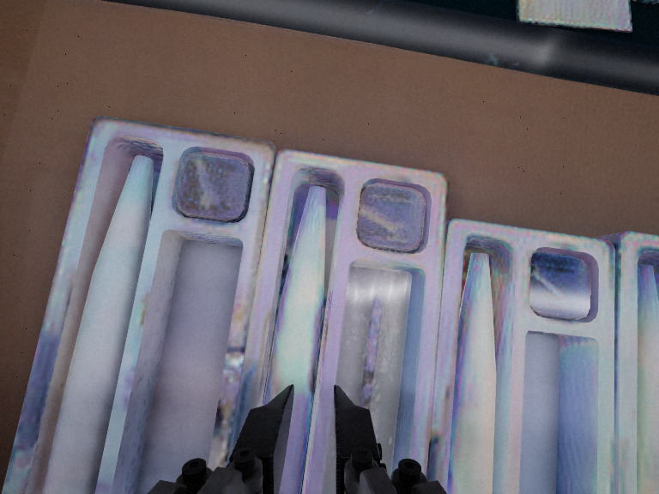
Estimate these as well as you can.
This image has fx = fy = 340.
- Is the gap between the camera and the rounded square block near x=549, y=289 smaller than 10 inches? Reply YES or NO.
- YES
- What distance is point x=549, y=11 from the camera at?
- 11.0 inches
- Quick one: depth of point x=91, y=406?
- 6.9 inches
- depth of point x=504, y=438
- 7.6 inches
